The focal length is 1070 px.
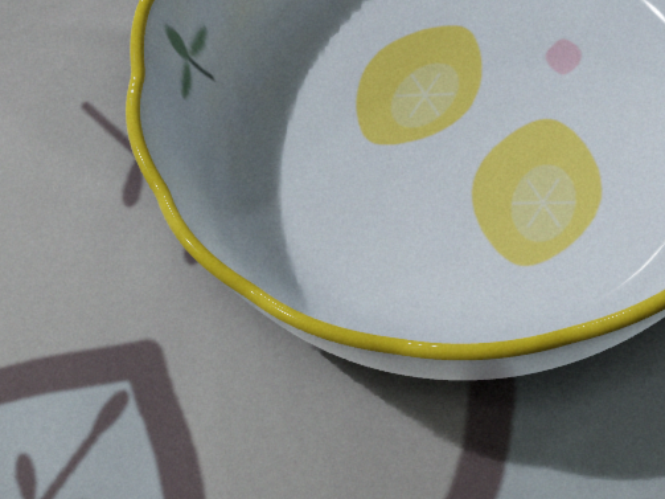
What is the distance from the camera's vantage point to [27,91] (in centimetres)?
29.1

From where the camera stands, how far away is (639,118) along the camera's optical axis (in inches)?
10.09

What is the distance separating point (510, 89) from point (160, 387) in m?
0.110

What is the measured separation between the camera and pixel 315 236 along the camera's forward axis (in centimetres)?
25.4

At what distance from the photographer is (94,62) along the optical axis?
0.293 metres

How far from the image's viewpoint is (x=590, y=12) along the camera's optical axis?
27.1 cm

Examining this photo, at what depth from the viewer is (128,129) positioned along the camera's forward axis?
22.6 centimetres

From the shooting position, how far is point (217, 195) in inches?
10.02

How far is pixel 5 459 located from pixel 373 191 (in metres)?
0.107

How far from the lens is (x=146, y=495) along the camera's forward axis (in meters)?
0.235

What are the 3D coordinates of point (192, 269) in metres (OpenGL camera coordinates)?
(-0.034, -0.005, -0.260)

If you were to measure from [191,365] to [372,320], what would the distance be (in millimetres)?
44

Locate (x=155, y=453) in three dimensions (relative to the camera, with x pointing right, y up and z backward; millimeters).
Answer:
(-40, -46, -239)

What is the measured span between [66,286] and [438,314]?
0.302 ft

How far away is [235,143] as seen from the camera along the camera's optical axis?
0.266m

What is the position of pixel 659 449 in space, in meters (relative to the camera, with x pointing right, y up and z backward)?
(0.068, -0.042, -0.225)

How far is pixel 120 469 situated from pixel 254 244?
0.199 feet
